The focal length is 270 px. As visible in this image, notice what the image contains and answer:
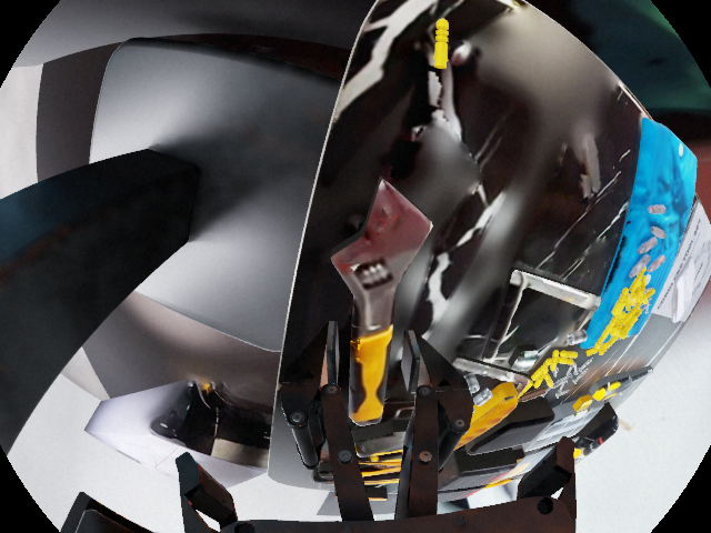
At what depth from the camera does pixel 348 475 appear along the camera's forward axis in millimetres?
61

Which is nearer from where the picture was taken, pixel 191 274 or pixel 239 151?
pixel 239 151

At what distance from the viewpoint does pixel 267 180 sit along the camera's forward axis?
41.1 cm

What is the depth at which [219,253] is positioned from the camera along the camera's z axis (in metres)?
0.473

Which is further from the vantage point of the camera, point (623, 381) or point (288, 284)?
point (288, 284)

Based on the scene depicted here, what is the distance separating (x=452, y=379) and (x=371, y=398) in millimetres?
82

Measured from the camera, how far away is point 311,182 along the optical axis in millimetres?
415

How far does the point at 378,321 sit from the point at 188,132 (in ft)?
1.483

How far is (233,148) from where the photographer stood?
0.383 meters

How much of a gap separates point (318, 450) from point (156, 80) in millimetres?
565

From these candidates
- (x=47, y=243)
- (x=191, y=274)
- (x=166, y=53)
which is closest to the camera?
(x=47, y=243)

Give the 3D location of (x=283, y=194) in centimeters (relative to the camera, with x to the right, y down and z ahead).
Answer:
(-11.6, -11.6, 42.3)

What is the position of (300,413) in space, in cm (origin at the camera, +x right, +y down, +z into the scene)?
(-1.8, 4.9, 8.0)

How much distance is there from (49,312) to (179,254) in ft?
1.140

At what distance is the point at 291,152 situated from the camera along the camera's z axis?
1.283 feet

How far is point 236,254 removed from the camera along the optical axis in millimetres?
474

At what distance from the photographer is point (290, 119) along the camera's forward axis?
36.6 cm

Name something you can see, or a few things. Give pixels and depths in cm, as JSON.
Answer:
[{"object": "adjustable wrench", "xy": [392, 213], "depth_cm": 10.4}]
